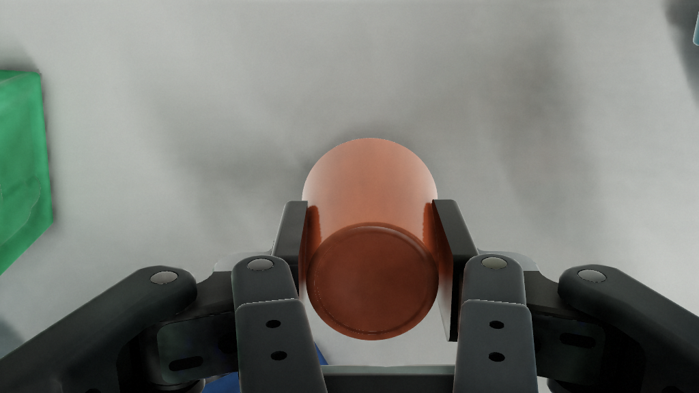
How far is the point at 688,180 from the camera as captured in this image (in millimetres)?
236

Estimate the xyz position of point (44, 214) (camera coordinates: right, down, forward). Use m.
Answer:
(-0.104, 0.006, 0.230)

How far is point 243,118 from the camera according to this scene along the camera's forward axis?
226 mm

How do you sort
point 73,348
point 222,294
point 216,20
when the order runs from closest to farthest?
1. point 73,348
2. point 222,294
3. point 216,20

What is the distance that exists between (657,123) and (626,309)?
0.422ft

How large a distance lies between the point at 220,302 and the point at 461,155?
122mm

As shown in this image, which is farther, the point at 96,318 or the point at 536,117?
the point at 536,117

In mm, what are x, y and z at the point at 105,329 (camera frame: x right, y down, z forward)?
(-41, 22, 114)

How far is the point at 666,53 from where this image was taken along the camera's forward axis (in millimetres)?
219

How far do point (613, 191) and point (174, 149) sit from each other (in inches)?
6.00

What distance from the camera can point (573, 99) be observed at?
225mm

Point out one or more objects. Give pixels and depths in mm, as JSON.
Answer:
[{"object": "orange cup", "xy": [373, 184], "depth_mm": 169}]

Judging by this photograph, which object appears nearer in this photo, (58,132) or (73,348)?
(73,348)

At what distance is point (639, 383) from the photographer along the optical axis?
129 mm

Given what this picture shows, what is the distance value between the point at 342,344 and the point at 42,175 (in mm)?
123

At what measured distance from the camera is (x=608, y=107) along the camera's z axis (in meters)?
0.226

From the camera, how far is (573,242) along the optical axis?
24.4 cm

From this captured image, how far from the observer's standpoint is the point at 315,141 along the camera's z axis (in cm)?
22.9
